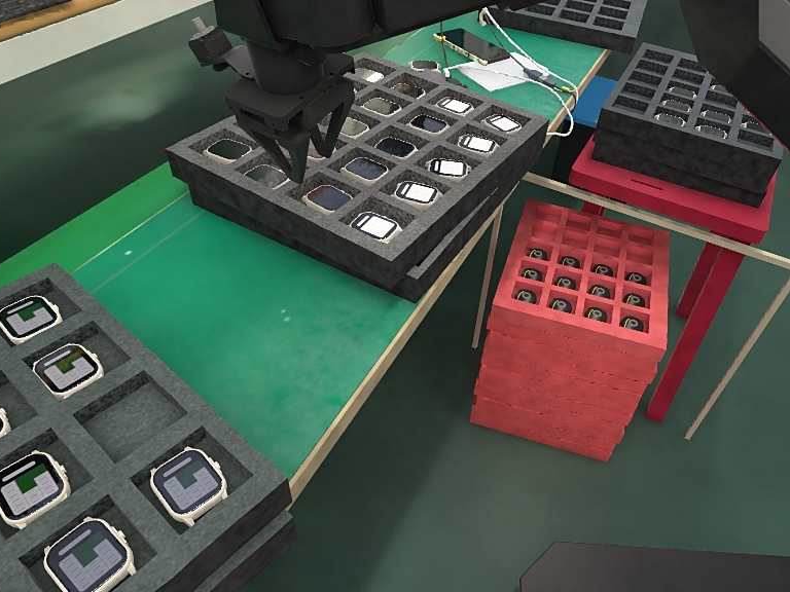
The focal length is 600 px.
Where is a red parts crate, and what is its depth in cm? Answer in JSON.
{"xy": [601, 241], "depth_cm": 132.9}
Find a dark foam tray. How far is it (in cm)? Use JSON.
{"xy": [654, 82], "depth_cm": 121.8}
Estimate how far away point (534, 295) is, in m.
1.19
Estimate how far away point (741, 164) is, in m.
1.04
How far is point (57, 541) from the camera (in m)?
0.38
